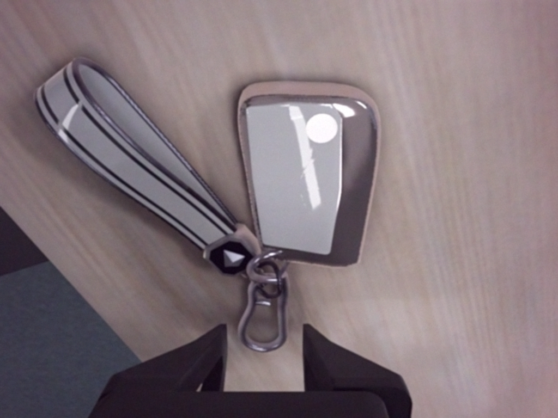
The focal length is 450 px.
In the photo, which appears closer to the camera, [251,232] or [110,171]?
[110,171]

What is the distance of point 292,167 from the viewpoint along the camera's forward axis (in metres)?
0.133

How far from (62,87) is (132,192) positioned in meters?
0.035

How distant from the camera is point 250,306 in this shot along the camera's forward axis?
184mm

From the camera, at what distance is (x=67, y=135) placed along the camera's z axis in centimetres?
12.2

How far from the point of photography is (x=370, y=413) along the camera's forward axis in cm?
10.2

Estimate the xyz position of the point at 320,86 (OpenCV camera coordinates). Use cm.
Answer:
(1.2, -3.5, 12.6)

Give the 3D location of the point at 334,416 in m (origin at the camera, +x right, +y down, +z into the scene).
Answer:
(0.013, 0.048, 0.102)

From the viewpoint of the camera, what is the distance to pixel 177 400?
107 millimetres

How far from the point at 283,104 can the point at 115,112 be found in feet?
0.173

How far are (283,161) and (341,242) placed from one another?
0.125ft

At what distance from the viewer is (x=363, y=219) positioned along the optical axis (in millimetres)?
148

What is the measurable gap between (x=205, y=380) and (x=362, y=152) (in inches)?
4.15

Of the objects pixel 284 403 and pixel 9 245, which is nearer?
pixel 284 403

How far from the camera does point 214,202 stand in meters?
0.154

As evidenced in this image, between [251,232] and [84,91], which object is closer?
[84,91]

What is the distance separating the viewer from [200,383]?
136 mm

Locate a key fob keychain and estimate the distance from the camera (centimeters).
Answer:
[290, 161], 13.2 centimeters
